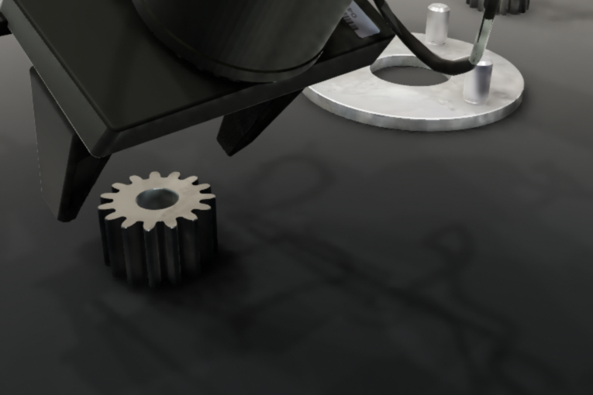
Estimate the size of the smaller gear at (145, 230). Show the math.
Physical span ≈ 4.2 cm
Edges: (101, 236), (216, 221)
Apparent span = √((216 − 101)² + (236 − 221)²) = 116 px
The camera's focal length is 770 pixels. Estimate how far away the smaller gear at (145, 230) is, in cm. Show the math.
Distance = focal length × physical span ÷ apparent span = 770 × 4.2 ÷ 116 = 27.9 cm
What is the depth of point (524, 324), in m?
0.28
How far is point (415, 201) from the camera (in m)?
0.35
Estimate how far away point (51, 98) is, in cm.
20.8
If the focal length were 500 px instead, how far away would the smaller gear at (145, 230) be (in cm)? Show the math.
Distance = focal length × physical span ÷ apparent span = 500 × 4.2 ÷ 116 = 18.1 cm
